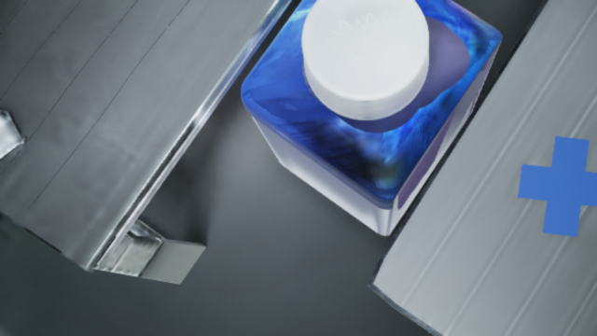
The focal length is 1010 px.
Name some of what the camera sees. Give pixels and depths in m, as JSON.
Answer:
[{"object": "white bottle cap", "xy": [340, 60], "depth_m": 0.305}]

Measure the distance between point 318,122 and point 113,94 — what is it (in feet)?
0.231

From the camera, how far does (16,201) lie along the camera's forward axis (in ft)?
1.121

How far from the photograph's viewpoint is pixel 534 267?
0.322 metres

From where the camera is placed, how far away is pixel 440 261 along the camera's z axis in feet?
1.065

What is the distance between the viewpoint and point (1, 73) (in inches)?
13.72

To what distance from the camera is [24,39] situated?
350 mm

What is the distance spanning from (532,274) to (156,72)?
14.1 centimetres

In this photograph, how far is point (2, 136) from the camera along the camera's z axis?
0.343m

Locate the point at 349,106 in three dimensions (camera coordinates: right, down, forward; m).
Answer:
(0.016, -0.019, 0.313)

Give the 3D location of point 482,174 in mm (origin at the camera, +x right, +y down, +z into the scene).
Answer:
(60, 2, 328)

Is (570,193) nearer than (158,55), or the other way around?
(570,193)

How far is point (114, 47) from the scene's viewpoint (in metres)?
0.347

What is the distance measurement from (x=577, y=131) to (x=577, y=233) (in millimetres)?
33

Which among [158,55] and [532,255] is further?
[158,55]

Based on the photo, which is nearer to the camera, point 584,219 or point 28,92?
point 584,219

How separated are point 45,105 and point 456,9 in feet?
0.476

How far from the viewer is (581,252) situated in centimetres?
32.1
